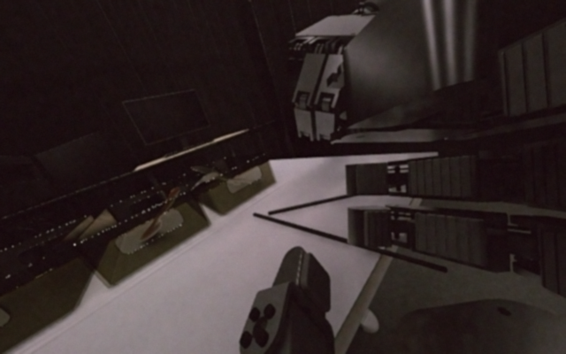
**farther from camera: the black chopstick @ (x=314, y=231) than the spot at pixel (x=416, y=209)?**
Yes

**Estimate, in the real 3D scene, the distance from the spot at pixel (x=437, y=350) to the spot at pixel (x=12, y=217).**
~137.5 cm

**Tell me how far into the scene the translucent basket @ (x=102, y=254) sits, measured from the camera.**
22.2 cm or so.

**Which lies at a shorter distance from the camera: the spot at pixel (x=437, y=350) or the spot at pixel (x=452, y=57)?**
The spot at pixel (x=452, y=57).

**The spot at pixel (x=284, y=149) to the black chopstick @ (x=314, y=231), how far?**
I get 135.4 cm.

**Depth estimate for the spot at pixel (x=12, y=217), please.**
67.8 cm from the camera.

